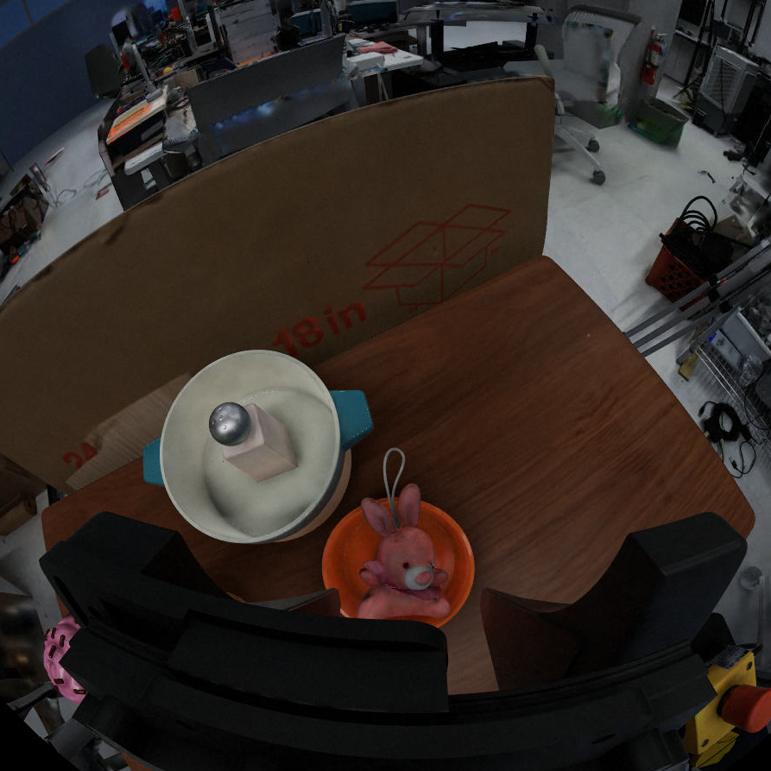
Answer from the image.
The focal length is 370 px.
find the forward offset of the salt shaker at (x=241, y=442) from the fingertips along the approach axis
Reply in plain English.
Around 2.7 in forward.

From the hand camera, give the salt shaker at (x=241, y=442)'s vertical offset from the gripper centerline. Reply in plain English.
The salt shaker at (x=241, y=442) is 1.4 in up.

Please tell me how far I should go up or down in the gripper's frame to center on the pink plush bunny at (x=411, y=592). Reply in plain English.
It's 1.8 in down.

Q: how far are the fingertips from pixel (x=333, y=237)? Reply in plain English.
roughly 9.2 in

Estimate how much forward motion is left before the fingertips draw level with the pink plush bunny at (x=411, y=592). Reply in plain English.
1.6 in from the fingertips.

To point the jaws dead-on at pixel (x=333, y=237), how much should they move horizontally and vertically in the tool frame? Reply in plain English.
You'd move 2.3 in left and 6.0 in up.

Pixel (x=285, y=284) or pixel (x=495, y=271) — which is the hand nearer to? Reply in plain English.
Pixel (x=285, y=284) is nearest.

